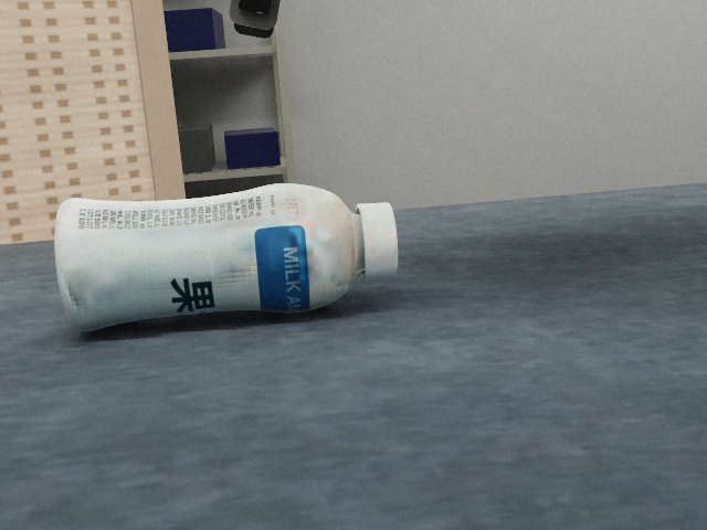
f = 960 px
range delta the surface at (51, 193) minus the white bottle located at (283, 260) (m) = 0.440
range delta the surface at (117, 251) minus the surface at (398, 463) (m) = 0.162
range delta the surface at (168, 283) minus the surface at (705, 368) (m) = 0.099
